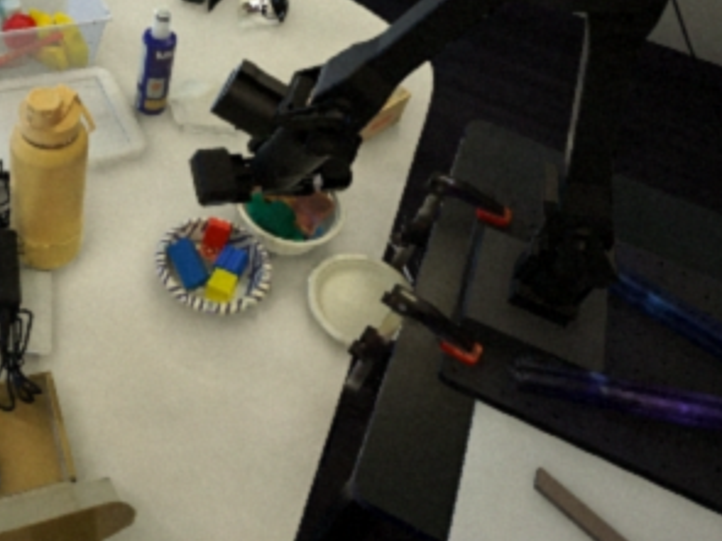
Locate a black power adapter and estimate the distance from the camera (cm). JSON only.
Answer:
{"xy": [6, 292], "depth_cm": 80.7}

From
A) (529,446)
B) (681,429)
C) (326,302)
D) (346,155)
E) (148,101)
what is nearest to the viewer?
(346,155)

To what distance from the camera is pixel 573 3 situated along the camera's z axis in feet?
1.97

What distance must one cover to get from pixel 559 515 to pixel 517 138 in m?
0.53

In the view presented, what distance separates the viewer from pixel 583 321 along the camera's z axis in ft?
2.96

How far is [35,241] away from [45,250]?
20 mm

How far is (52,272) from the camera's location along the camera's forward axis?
92.0cm

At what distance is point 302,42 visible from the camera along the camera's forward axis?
137.6 cm

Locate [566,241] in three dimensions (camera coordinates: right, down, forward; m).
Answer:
(0.181, -0.032, 0.782)

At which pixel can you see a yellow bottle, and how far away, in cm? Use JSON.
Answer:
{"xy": [57, 201], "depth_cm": 82.7}

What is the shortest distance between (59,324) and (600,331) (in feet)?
1.96

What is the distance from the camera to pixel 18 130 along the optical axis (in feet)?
2.54

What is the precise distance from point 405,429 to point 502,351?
5.86 inches

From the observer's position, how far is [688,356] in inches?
37.48

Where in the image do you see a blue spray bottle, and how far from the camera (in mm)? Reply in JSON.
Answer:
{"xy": [152, 72], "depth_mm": 1074}

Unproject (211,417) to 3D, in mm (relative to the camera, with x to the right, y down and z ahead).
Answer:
(-174, 166, 885)

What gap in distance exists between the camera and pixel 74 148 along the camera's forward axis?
2.592 feet

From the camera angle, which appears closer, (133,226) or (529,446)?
(529,446)

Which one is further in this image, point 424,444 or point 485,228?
point 485,228

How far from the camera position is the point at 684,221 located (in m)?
1.12
